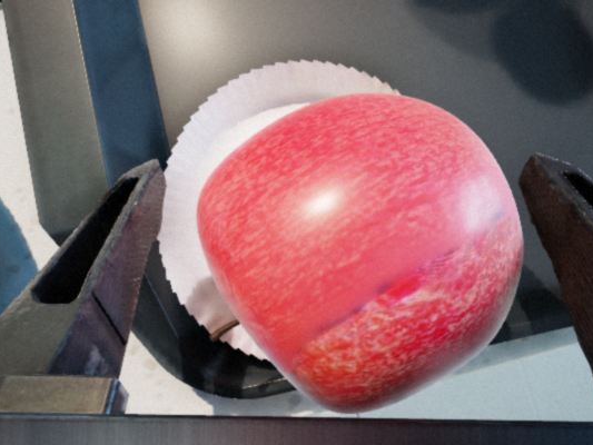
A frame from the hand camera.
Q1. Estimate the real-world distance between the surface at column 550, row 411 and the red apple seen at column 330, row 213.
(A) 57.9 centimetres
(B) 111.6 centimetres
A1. B

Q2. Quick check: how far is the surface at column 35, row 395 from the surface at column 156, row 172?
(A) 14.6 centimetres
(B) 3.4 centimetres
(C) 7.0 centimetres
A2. C

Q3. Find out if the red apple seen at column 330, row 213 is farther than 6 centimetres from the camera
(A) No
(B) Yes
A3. B

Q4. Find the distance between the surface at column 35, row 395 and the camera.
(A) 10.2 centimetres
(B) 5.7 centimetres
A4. B

